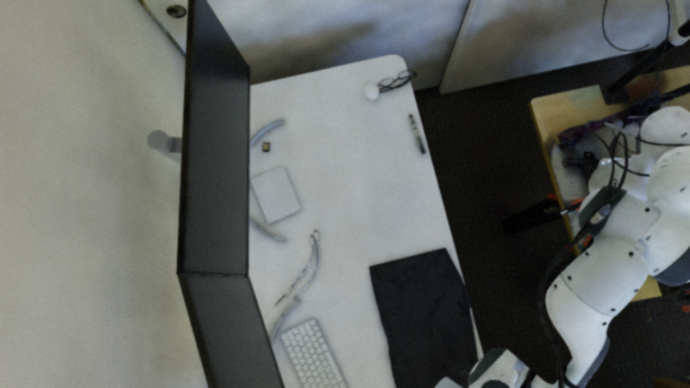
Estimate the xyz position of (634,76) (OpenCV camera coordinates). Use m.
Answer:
(0.872, -0.353, 1.253)

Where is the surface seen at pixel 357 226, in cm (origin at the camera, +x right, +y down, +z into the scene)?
(3.8, 10.3, 130.9)

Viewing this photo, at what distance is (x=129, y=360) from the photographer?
2.614 ft

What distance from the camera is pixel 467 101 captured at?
7.154 feet

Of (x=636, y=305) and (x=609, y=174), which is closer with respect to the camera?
(x=609, y=174)

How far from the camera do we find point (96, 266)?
2.489 feet

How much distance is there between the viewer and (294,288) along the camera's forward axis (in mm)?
1279

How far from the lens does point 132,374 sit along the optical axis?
2.610 ft

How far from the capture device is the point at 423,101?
2195 mm

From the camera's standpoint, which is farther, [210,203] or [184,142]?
[210,203]

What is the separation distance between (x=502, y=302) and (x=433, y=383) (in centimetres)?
91.7

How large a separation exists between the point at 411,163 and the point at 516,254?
978 millimetres

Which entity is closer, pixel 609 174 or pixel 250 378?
pixel 250 378

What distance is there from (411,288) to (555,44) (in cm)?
140.5

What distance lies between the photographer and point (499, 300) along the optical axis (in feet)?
6.438

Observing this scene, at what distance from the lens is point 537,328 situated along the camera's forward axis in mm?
1927

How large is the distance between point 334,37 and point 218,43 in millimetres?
691
